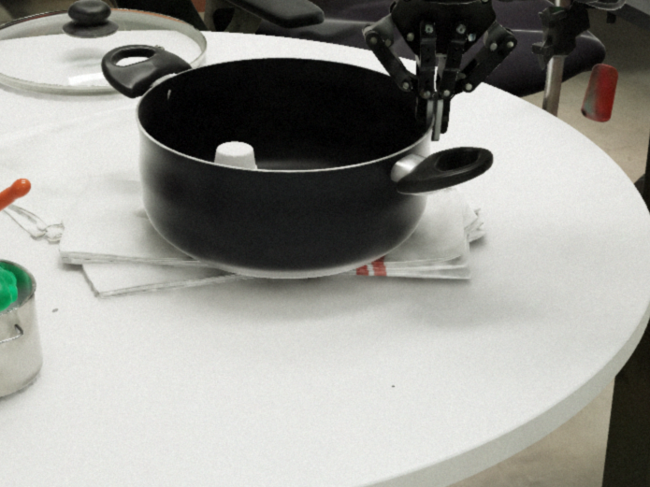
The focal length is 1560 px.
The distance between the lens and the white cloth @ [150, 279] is 1234 millimeters.
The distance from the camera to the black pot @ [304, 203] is 1181 millimeters.
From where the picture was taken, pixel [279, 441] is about 1048 millimeters away.
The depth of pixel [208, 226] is 1204 millimeters.
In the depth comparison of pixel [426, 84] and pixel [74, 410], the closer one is pixel [74, 410].
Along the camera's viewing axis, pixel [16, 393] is 1099 millimeters out.
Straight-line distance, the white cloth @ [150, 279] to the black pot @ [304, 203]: 146 millimeters.
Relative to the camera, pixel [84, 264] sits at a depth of 1258 millimeters.
